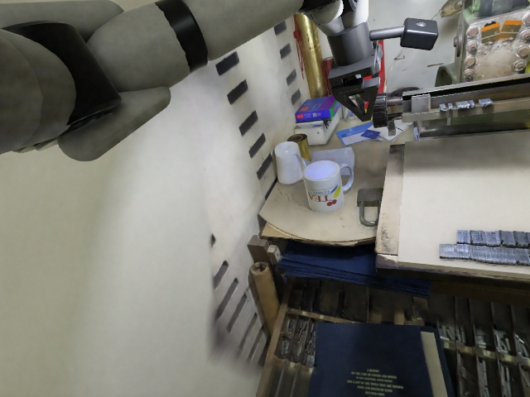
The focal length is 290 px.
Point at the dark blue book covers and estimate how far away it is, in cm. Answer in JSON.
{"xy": [306, 266], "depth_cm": 66.4}
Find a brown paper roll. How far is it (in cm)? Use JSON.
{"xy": [269, 302], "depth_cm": 73.1}
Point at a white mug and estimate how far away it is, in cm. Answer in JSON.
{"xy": [324, 175], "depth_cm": 65.2}
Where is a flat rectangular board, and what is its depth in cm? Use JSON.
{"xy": [449, 158], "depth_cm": 53.9}
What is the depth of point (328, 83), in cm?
104.9
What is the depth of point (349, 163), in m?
0.82
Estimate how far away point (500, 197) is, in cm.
43.7
